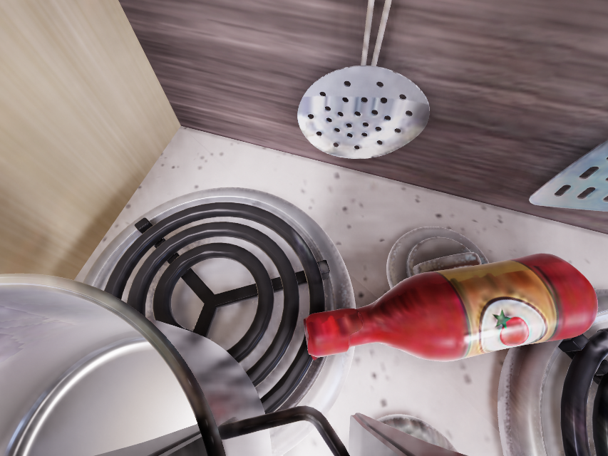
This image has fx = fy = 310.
Input: Depth of the point at [26, 9] from the viewer? Answer in mm. Number only.
Output: 111
Input: What depth would a depth sensor at the camera report for the silver slotted skimmer at pixel [370, 149]? Answer in mm. Number only.
Output: 157
Input: Is the point at [170, 70] more in the foreground than the red ketchup bottle at pixel [409, 312]? True or false?
Output: false
Input: Distance from camera to the point at [551, 451]: does it exceed 230 millimetres? True or false?
Output: false
Input: Can you tell how far the point at [261, 261] is from the camera? Answer in mm. Number only.
Output: 160
Input: the point at [340, 270] vs the point at [339, 21], which is further away
Output: point at [340, 270]
Input: If I'm looking through this camera, how far away is the point at [139, 83]? Answer in mm. Number only.
Output: 167
Input: How far apart are the point at [26, 9] and the silver slotted skimmer at pixel [370, 149] in real space, point to point? Answer in mm. Number only.
Output: 145
